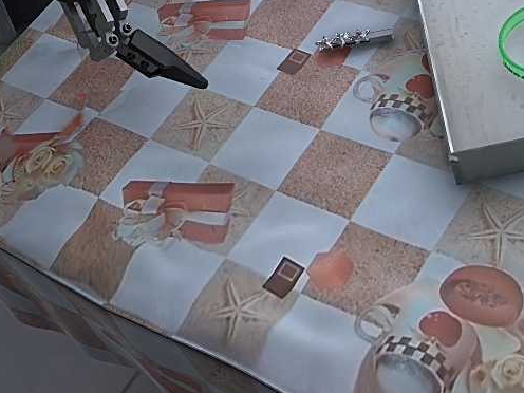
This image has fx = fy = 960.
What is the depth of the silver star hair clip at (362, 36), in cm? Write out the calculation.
Real size ≈ 6.6 cm
Opposite edges: (315, 44), (392, 31)
Size in the image = √((392 - 315)² + (44 - 31)²) = 78 px
Depth = focal length × real size / size in the image = 960 × 6.6 / 78 = 81.2 cm
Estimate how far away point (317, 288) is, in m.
0.658
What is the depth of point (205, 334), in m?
0.658
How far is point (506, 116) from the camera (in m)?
0.709
